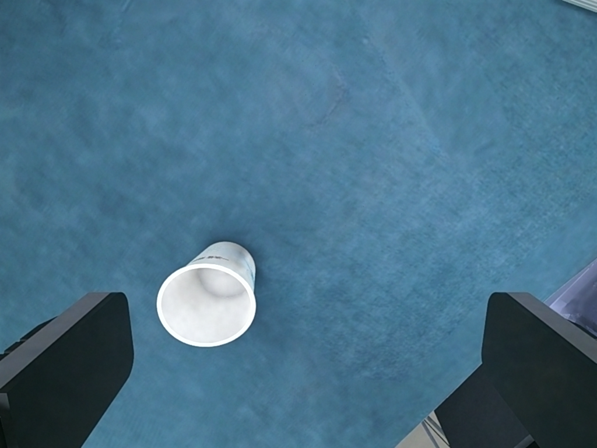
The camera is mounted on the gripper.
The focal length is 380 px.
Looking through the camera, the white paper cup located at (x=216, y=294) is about 14.3 inches away.
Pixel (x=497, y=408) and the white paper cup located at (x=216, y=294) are 14.4 inches apart.
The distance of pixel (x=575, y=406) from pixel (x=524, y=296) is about 1.0 inches.
